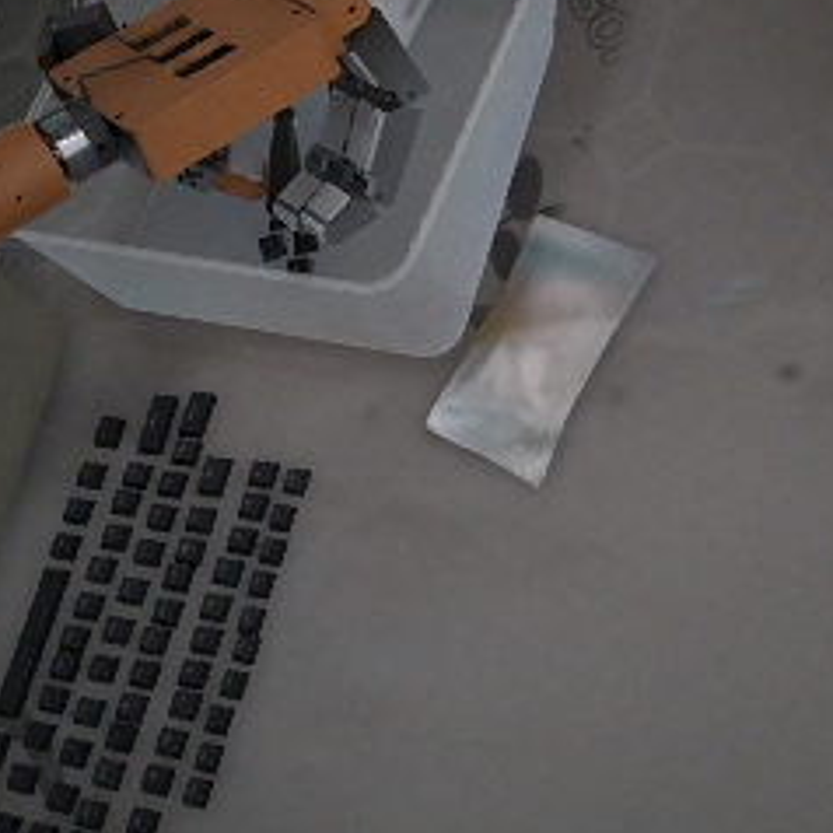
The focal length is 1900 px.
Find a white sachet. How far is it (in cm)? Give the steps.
Position in the image: (530, 404)
Edges: (483, 454), (596, 234)
Span in the image = sqrt((596 - 483)**2 + (454 - 234)**2) = 247 px
Real span ~ 15.3 cm
Depth = focal length * real span / span in the image = 1900 * 15.3 / 247 = 117.7 cm
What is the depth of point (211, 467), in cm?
115.8
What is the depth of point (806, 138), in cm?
115.1
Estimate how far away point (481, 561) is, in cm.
108.2
